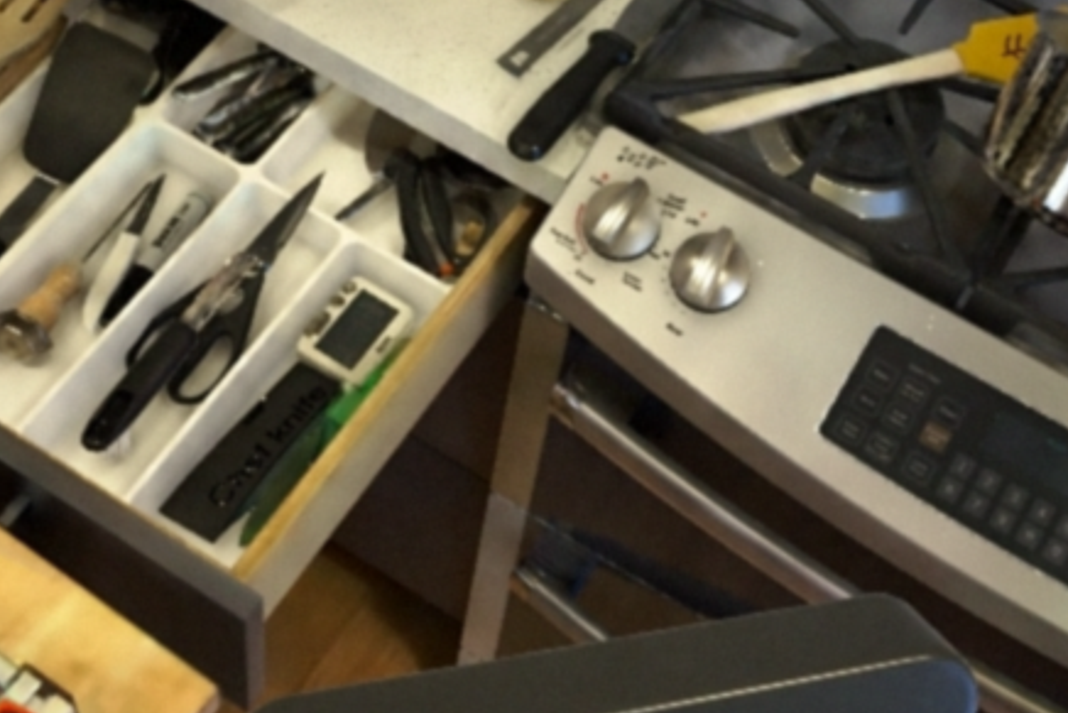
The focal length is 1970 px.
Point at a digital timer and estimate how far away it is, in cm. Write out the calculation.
Location: (376, 319)
Edge pixels: (326, 308), (384, 358)
Span in the image = sqrt((384 - 326)**2 + (358 - 308)**2) = 77 px
Actual span ~ 5.8 cm
Depth = focal length * actual span / span in the image = 1970 * 5.8 / 77 = 148.4 cm
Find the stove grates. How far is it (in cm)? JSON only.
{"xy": [635, 113], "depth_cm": 136.0}
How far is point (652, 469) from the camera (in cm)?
139.3
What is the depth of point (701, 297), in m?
1.283
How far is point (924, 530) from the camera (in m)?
1.253
